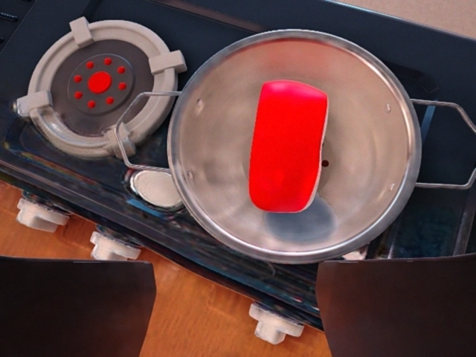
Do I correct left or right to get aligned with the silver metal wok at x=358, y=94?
right

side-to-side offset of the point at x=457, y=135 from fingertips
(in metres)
0.102 metres right

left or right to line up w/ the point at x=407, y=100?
right

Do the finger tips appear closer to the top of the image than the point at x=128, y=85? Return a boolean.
false

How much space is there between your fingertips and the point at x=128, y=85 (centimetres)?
13.1 centimetres

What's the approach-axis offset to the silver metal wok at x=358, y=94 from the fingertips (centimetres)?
8.5 centimetres

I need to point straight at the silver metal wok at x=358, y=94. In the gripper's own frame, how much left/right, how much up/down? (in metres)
0.055 metres right, 0.028 metres up

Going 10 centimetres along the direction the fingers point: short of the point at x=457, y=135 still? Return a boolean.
false

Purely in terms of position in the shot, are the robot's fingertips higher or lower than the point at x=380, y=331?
higher

